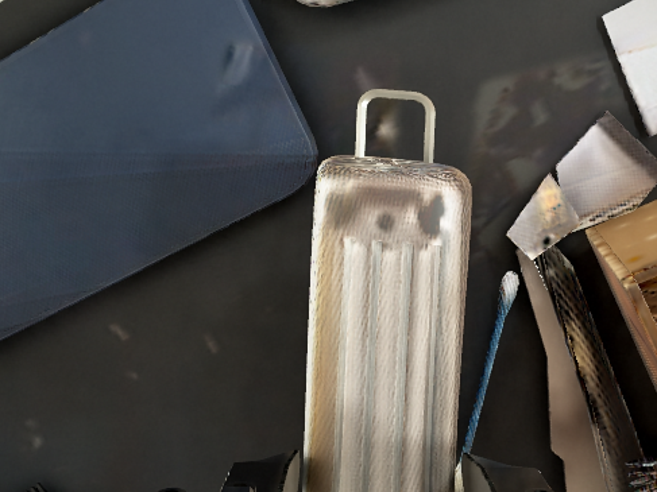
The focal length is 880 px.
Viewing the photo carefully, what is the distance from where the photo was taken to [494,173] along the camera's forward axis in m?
0.270

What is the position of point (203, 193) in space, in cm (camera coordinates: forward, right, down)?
(27.2, -3.9, -1.6)

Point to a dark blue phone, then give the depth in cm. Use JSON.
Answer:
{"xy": [169, 85], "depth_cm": 26.5}

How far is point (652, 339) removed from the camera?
0.216 meters

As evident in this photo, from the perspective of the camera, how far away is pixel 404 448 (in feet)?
0.709

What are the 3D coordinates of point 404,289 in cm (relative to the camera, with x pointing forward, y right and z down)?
(20.9, 1.8, 1.0)

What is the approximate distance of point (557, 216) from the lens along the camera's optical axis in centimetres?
26.3

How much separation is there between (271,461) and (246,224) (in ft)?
0.318

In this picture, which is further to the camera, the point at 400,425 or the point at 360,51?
the point at 360,51

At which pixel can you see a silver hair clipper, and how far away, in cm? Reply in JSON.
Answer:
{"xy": [398, 306], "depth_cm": 21.0}

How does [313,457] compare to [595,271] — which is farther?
[595,271]

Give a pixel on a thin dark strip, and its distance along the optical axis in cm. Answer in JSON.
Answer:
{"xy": [579, 382], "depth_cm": 27.5}

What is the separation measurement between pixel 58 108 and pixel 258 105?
63mm

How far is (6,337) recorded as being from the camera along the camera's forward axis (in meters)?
0.295

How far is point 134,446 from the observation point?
30.9 cm

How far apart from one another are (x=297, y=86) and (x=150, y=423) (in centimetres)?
12.8

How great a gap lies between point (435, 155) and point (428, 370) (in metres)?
0.082

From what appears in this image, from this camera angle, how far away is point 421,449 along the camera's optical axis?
216mm

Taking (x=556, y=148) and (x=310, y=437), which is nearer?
(x=310, y=437)

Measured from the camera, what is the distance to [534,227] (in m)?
0.264
